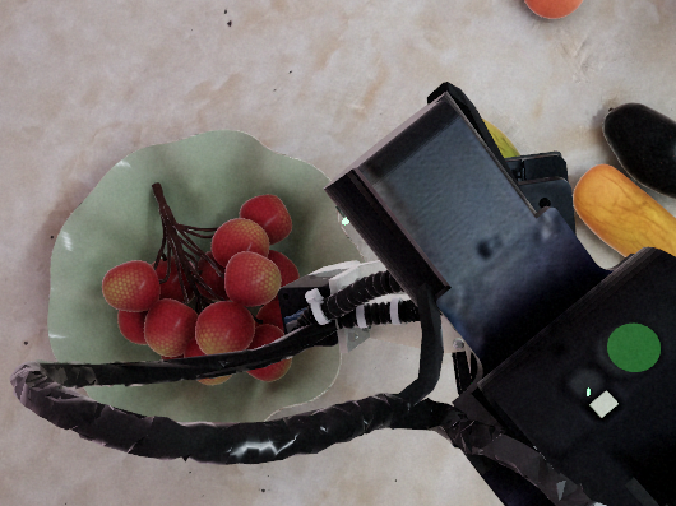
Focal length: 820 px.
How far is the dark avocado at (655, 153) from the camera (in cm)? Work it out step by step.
Real size: about 5.0 cm
Endpoints: (641, 183), (673, 120)
Size in pixels = sqrt((673 - 641)^2 + (183 - 120)^2) = 71 px
Depth = focal length * real size / size in pixels = 820 * 5.0 / 71 = 57.7 cm
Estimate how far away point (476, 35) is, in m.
0.67
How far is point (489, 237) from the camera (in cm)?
26.8
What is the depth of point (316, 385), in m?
0.57
